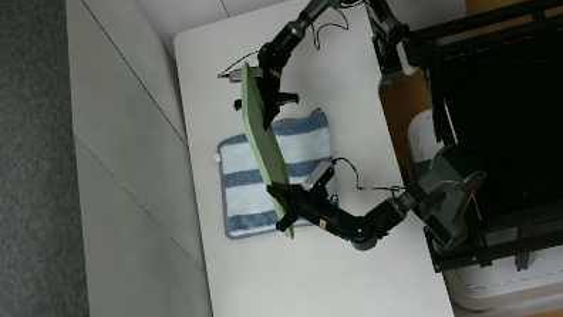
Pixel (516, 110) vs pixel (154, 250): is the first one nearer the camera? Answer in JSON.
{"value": false}
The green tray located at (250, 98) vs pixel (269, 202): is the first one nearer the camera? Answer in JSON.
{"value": true}
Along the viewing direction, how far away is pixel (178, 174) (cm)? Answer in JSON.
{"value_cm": 235}
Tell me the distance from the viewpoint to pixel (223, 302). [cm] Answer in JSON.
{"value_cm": 230}
